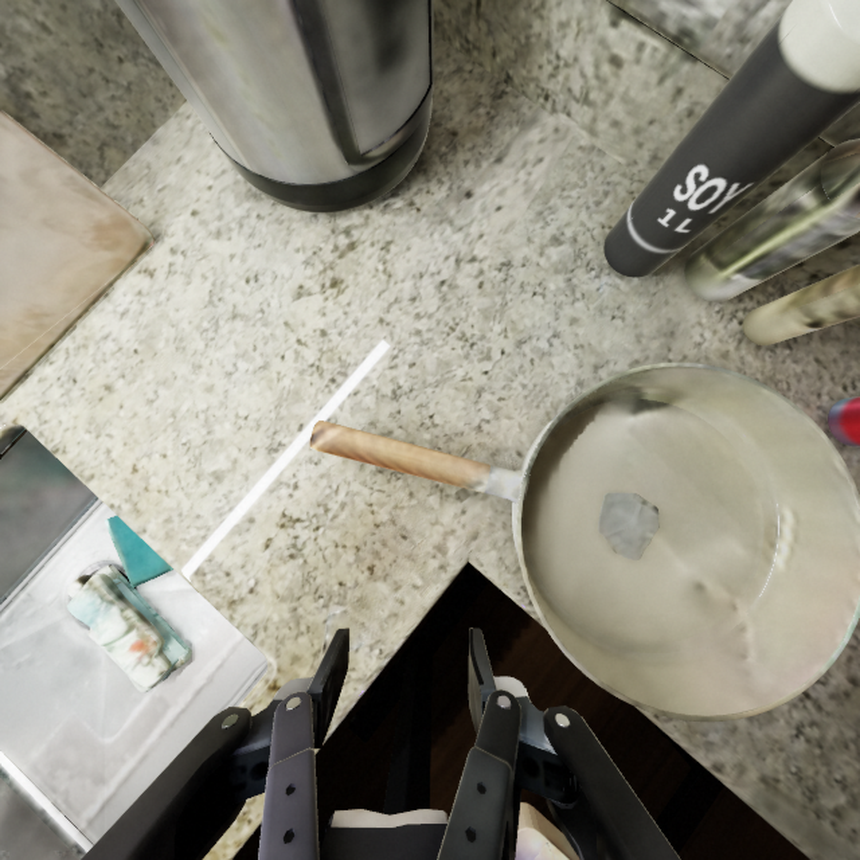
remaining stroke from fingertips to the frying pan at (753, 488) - 12.0 cm.
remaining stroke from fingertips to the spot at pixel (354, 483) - 12.9 cm.
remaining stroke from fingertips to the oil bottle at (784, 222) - 4.9 cm.
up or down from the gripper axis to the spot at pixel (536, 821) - Down.
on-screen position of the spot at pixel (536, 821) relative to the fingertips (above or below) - Below.
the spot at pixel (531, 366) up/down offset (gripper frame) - Up by 19.4 cm.
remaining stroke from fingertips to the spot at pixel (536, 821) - 14.9 cm.
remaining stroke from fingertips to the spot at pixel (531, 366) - 12.9 cm.
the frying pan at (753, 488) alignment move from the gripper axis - Right by 34.2 cm / up by 6.3 cm.
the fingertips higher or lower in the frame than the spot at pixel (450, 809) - Higher.
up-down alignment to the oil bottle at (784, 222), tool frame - Up by 28.7 cm.
